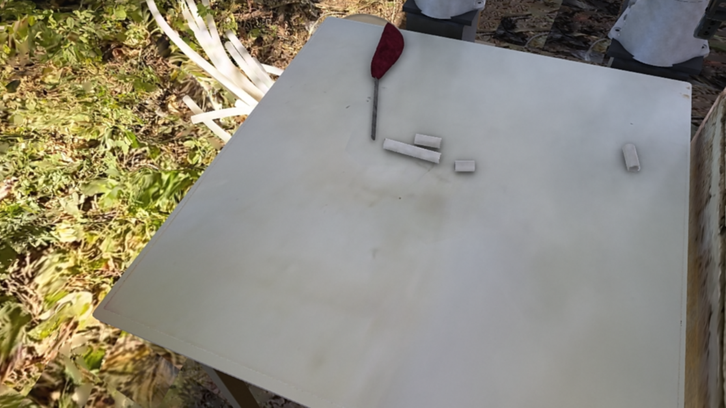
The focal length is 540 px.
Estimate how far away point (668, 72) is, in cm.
109.9
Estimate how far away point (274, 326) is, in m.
0.850
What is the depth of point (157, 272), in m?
0.934
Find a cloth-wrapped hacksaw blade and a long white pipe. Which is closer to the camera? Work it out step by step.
Cloth-wrapped hacksaw blade: pixel (386, 49), depth ~ 119.7 cm
Long white pipe: pixel (433, 155), depth ~ 100.5 cm
Depths: 100.5 < 119.7
Answer: long white pipe
